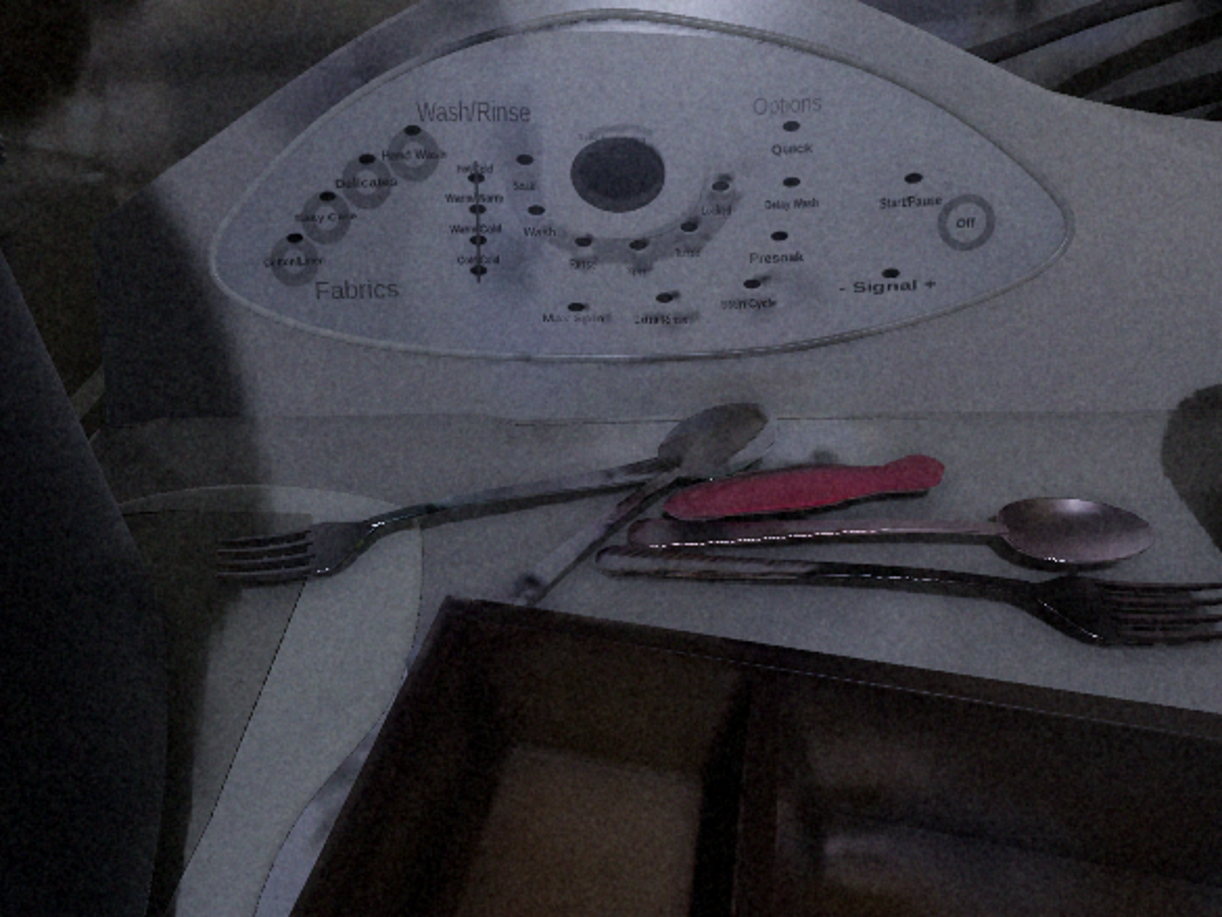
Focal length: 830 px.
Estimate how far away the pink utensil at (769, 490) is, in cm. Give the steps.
True size ≈ 10.4 cm
Opposite edges: (662, 506), (943, 466)
Size in pixels = √((943 − 662)² + (506 − 466)²) = 284 px
Depth = focal length × true size ÷ size in pixels = 830 × 10.4 ÷ 284 = 30.4 cm
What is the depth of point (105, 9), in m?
0.608
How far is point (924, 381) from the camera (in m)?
0.347
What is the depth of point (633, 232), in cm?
34.9
